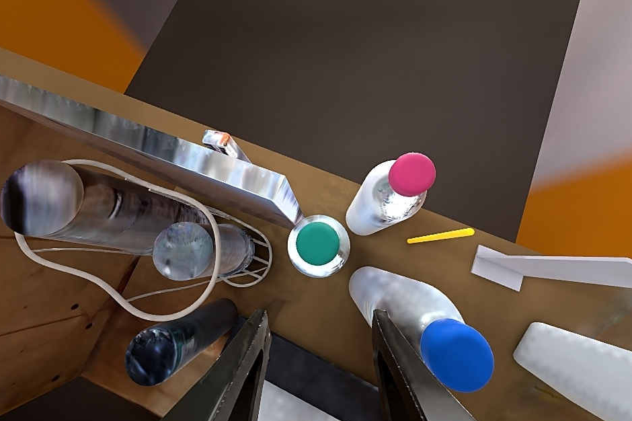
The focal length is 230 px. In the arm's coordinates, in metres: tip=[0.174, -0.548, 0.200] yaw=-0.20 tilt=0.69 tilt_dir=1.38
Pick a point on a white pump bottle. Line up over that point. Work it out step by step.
White pump bottle: pixel (591, 385)
Where the gripper would land: (322, 274)
Offset right in the picture ≈ 0.244 m
Offset up in the picture ≈ -0.089 m
Picture right, in the arm's axes = (cos(yaw), sin(yaw)) = (cos(-0.20), sin(-0.20)) = (0.980, -0.199)
Picture up, in the arm's axes = (-sin(yaw), cos(yaw)) = (0.199, 0.980)
Move = offset right · picture right + offset up · picture up = 0.244 · (0.980, -0.199) + (-0.089) · (0.199, 0.980) = (0.221, -0.136) m
Goal = tip + move = (0.174, -0.548) + (0.221, -0.136) = (0.395, -0.684) m
Distance to move = √(0.221² + (-0.136)²) = 0.259 m
Lined up before moving (within 0.02 m)? 0.259 ≥ 0.02, so no
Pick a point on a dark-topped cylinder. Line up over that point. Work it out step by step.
Dark-topped cylinder: pixel (213, 326)
Where the gripper would land: (322, 274)
Offset right in the picture ≈ -0.117 m
Offset up in the picture ≈ -0.049 m
Picture right, in the arm's axes = (cos(yaw), sin(yaw)) = (cos(-0.20), sin(-0.20)) = (0.980, -0.199)
Picture up, in the arm's axes = (-sin(yaw), cos(yaw)) = (0.199, 0.980)
Move = offset right · picture right + offset up · picture up = -0.117 · (0.980, -0.199) + (-0.049) · (0.199, 0.980) = (-0.124, -0.025) m
Goal = tip + move = (0.174, -0.548) + (-0.124, -0.025) = (0.050, -0.573) m
Distance to move = √((-0.124)² + (-0.025)²) = 0.126 m
Lined up before moving (within 0.02 m)? 0.126 ≥ 0.02, so no
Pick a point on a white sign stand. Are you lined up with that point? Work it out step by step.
White sign stand: pixel (599, 274)
Where the gripper would land: (322, 274)
Offset right in the picture ≈ 0.241 m
Offset up in the picture ≈ 0.010 m
Picture right, in the arm's axes = (cos(yaw), sin(yaw)) = (cos(-0.20), sin(-0.20)) = (0.980, -0.199)
Picture up, in the arm's axes = (-sin(yaw), cos(yaw)) = (0.199, 0.980)
Move = offset right · picture right + offset up · picture up = 0.241 · (0.980, -0.199) + 0.010 · (0.199, 0.980) = (0.238, -0.038) m
Goal = tip + move = (0.174, -0.548) + (0.238, -0.038) = (0.412, -0.586) m
Distance to move = √(0.238² + (-0.038)²) = 0.241 m
Lined up (within 0.02 m)? 0.241 ≥ 0.02, so no
